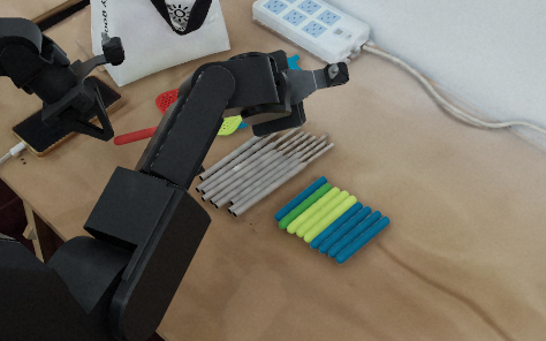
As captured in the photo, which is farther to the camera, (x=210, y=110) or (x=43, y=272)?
(x=210, y=110)

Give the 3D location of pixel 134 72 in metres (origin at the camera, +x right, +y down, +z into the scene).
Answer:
(-0.227, -0.161, 1.347)

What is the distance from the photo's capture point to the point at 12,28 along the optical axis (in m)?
1.03

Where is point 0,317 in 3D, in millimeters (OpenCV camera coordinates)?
(-234, 126, 709)

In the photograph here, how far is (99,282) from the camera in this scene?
83.5 centimetres

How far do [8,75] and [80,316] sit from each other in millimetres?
377

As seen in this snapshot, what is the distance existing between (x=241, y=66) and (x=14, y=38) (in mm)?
291

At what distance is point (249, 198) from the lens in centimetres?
119.9

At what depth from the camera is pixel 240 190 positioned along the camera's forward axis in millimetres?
1208

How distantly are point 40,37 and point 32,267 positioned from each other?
434mm

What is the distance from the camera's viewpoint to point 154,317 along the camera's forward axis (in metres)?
0.88

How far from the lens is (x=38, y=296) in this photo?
74.4cm

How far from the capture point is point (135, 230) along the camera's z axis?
86.0cm

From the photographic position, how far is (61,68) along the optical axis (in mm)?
1067

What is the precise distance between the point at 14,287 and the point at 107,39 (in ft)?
1.47

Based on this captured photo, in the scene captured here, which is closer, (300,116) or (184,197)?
(184,197)

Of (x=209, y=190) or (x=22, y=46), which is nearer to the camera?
(x=22, y=46)
